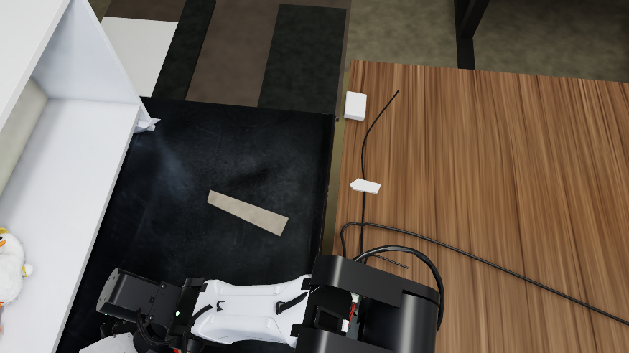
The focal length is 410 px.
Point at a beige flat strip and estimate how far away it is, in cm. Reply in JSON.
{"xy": [252, 212], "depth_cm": 83.4}
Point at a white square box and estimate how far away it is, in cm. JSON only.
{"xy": [357, 107], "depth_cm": 96.7}
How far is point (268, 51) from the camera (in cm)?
105.5
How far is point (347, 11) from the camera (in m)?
1.11
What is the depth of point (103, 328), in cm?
59.3
